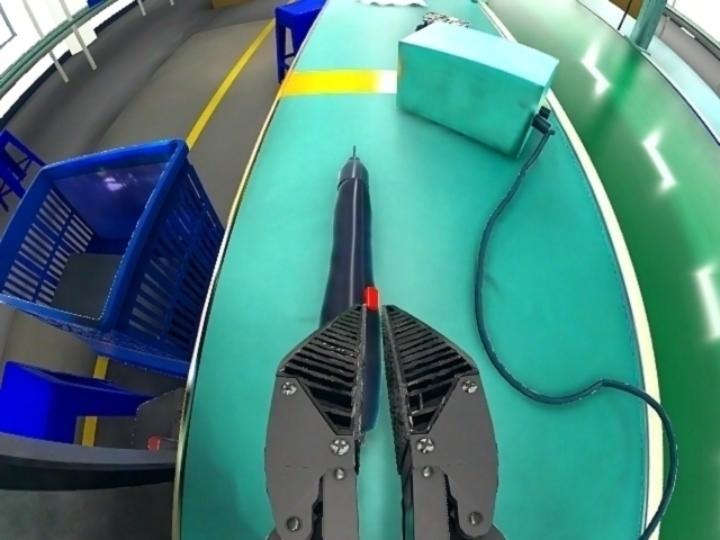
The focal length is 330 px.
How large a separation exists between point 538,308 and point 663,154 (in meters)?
0.407

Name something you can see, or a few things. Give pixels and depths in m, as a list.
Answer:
- dark screwdriver cord [491,224]: 0.252 m
- blue crate [131,200]: 0.734 m
- teal power box [496,87]: 0.255 m

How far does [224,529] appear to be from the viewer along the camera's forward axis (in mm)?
166

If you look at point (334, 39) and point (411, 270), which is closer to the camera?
point (411, 270)

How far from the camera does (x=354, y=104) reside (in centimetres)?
36.1

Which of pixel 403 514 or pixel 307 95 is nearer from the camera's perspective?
pixel 403 514

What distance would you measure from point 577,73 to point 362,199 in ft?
1.745

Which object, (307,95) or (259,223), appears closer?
(259,223)

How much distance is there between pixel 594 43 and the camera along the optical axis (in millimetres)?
536

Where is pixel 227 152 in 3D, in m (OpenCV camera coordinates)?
(-0.601, -0.535, 1.355)

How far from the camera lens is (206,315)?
241 mm

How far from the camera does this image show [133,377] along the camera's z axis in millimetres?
889

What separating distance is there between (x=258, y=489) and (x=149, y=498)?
0.224 metres

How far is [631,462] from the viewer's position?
0.546ft

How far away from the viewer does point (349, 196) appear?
249 millimetres

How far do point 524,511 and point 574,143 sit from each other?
38.0 centimetres

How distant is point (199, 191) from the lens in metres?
0.694

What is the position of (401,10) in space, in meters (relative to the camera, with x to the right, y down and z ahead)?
(0.086, -0.542, 0.538)
